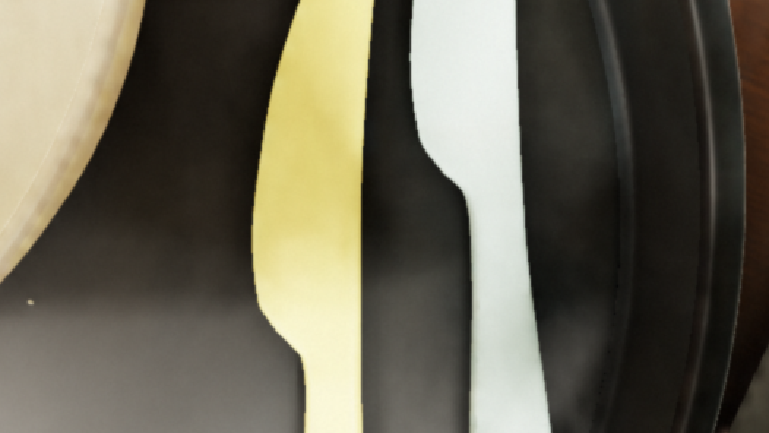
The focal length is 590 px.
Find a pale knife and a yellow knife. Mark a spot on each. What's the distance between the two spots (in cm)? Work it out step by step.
Pale knife: at (445, 91), depth ≈ 12.1 cm
Yellow knife: at (297, 187), depth ≈ 11.9 cm
Difference in the image plane ≈ 3.6 cm
Depth difference = 12.1 − 11.9 = 0.2 cm
Distance = √(difference in the image plane² + depth difference²) = √(3.6² + 0.2²) = 3.6 cm
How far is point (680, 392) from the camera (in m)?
0.127
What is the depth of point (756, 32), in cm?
13.8
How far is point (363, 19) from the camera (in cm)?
11.3
